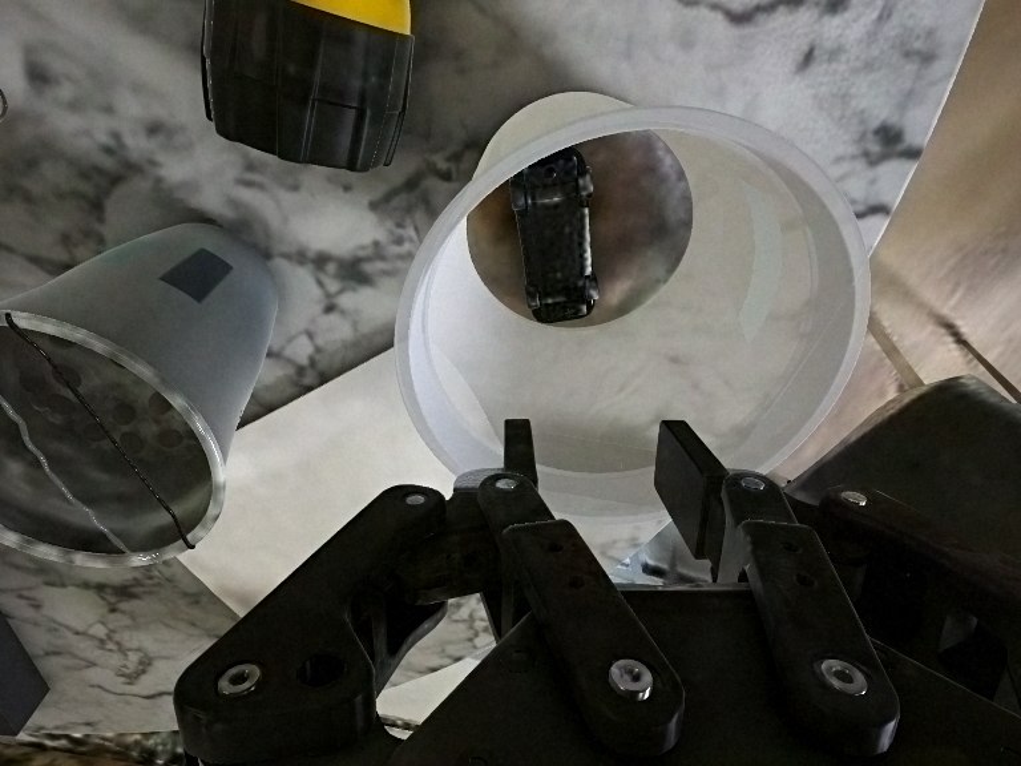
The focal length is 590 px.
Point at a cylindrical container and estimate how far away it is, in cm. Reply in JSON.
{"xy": [100, 418], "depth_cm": 17.4}
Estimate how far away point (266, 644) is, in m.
0.079
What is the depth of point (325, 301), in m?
0.288
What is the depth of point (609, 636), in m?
0.076
